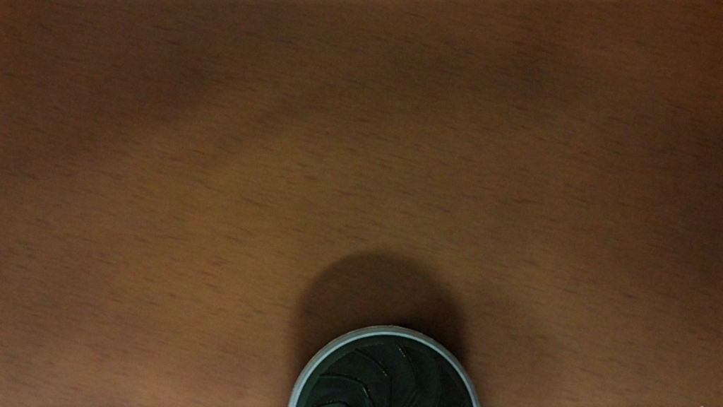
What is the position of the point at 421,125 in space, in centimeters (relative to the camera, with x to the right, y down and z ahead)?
(1.9, -2.5, 20.1)

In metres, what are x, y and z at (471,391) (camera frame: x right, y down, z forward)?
(0.029, 0.050, 0.169)

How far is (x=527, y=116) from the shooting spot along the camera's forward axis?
201 millimetres

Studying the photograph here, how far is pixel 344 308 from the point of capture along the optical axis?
193 mm

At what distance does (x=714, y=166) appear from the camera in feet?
0.655

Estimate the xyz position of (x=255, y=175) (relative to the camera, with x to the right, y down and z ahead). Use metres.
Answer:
(-0.033, -0.009, 0.198)

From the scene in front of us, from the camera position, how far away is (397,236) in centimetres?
19.6

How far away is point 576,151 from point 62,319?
0.546ft

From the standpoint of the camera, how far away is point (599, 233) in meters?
0.197

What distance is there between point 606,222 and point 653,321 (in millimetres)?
33

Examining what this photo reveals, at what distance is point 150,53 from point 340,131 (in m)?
0.066

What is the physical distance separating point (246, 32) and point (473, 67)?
7.4 centimetres

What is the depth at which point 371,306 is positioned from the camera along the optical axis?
0.194m

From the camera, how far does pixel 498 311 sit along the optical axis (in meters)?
0.194

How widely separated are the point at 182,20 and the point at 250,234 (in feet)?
0.238

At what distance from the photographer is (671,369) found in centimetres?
19.2

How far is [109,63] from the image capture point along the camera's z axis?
202mm

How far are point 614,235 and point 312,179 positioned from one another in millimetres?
95
